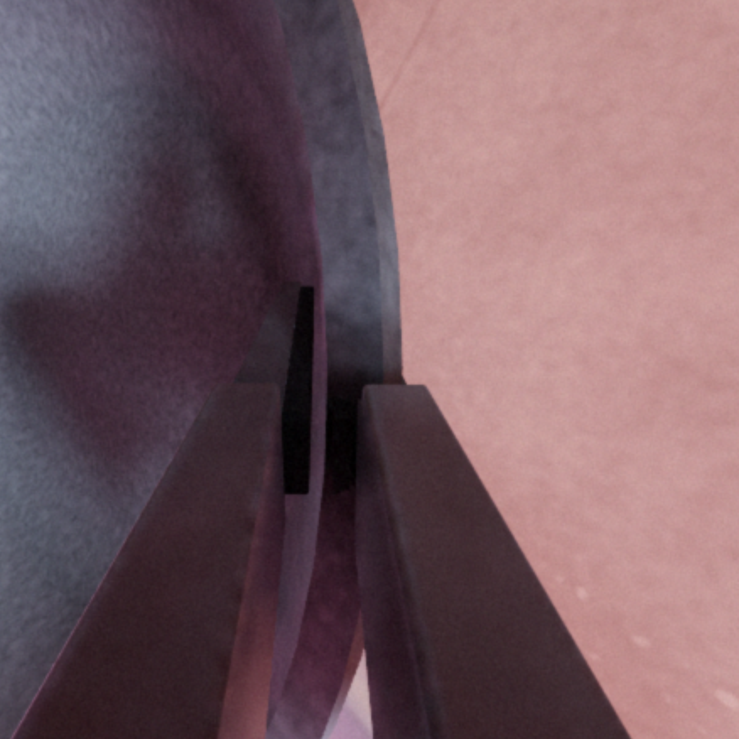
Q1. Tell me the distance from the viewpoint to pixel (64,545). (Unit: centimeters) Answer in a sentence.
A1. The camera sees pixel (64,545) at a depth of 16.5 cm.

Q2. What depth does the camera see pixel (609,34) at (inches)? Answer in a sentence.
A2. Looking through the camera, pixel (609,34) is about 9.2 in away.

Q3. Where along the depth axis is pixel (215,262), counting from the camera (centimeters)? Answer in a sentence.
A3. The camera sees pixel (215,262) at a depth of 11.4 cm.

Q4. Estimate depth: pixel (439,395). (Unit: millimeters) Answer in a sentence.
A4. Relative to the camera, pixel (439,395) sits at a depth of 317 mm.

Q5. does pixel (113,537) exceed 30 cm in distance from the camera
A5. nope

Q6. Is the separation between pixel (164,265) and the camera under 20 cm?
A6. yep

